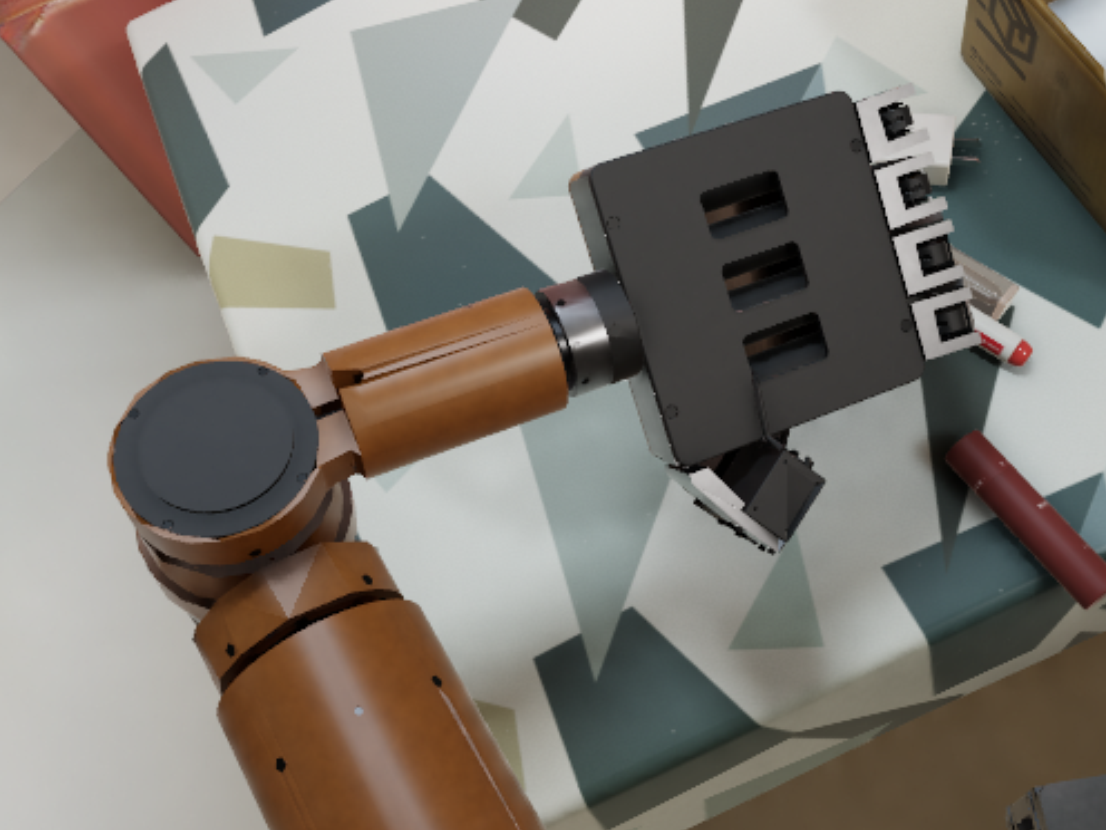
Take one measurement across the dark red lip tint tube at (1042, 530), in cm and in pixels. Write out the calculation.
Physical size ≈ 7.5 cm
Endpoints: (993, 477), (1105, 597)
Size in the image = √((1105 − 993)² + (597 − 477)²) = 164 px
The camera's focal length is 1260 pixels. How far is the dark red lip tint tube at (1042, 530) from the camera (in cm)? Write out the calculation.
Distance = focal length × physical size ÷ size in the image = 1260 × 7.5 ÷ 164 = 57.6 cm
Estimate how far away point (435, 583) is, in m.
0.663
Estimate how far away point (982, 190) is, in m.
0.710
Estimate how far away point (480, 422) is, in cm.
47.5
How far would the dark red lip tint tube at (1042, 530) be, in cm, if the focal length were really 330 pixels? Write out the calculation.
Distance = focal length × physical size ÷ size in the image = 330 × 7.5 ÷ 164 = 15.1 cm
